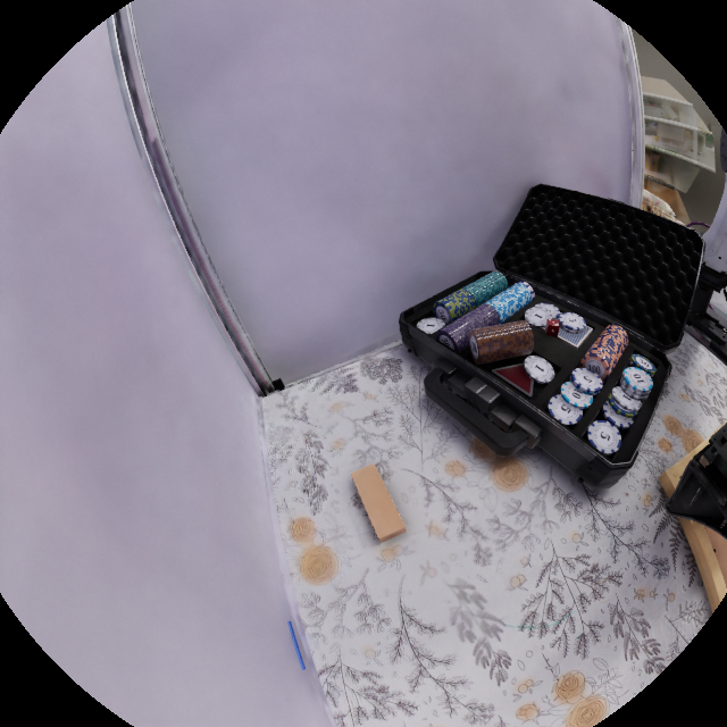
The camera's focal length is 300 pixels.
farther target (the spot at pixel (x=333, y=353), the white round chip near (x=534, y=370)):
the spot at pixel (x=333, y=353)
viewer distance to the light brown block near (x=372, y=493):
26 cm
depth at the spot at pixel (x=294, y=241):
38 cm
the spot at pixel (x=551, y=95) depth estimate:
32 cm
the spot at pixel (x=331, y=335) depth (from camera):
49 cm
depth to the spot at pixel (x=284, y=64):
22 cm
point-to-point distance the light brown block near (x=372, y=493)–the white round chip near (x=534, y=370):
21 cm
